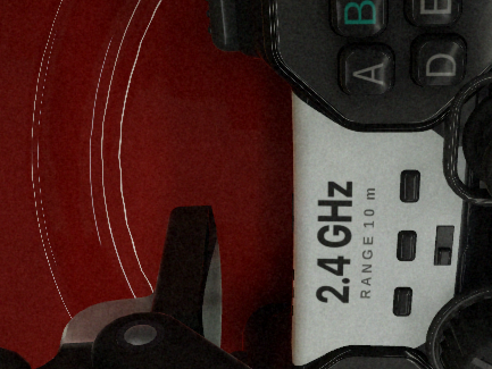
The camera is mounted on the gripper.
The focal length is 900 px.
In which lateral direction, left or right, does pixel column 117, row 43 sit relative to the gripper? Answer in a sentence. With the gripper as reference, pixel column 117, row 43 sits to the left.
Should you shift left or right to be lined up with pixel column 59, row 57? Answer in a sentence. To line up with pixel column 59, row 57, the gripper must shift left.
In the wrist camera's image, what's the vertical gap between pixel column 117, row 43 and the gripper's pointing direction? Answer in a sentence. In the wrist camera image, the vertical offset of pixel column 117, row 43 from the gripper's pointing line is 2.4 centimetres up.
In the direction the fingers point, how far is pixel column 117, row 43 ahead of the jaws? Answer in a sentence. Depth-wise, along the approach, pixel column 117, row 43 lies in front of the fingers by 3.6 centimetres.
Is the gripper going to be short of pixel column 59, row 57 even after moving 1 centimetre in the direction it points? yes
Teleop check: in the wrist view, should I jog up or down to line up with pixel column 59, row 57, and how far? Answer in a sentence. The up/down move of the end effector in its own frame that lines it up with pixel column 59, row 57 is 2.3 centimetres up.
